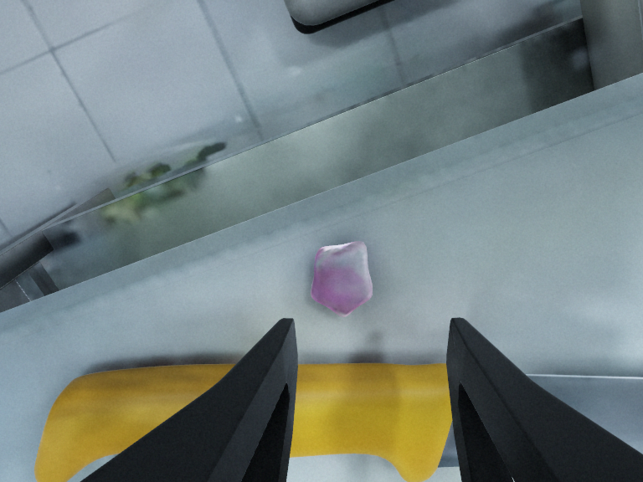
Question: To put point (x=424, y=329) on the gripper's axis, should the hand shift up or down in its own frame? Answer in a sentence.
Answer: In gripper coordinates, the vertical direction toward point (x=424, y=329) is down.

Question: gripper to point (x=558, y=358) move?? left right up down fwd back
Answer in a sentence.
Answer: Go 6.5 cm to the right, 4.3 cm down and 3.7 cm forward.

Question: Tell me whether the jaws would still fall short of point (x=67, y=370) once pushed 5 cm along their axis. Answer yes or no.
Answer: No.

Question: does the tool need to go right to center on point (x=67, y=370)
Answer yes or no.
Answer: No.

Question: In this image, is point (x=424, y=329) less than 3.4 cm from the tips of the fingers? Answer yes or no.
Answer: No.

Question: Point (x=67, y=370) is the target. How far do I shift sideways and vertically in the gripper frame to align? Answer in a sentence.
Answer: To center point (x=67, y=370) on the tool axis, the gripper moves 10.5 cm to the left and 4.9 cm down.

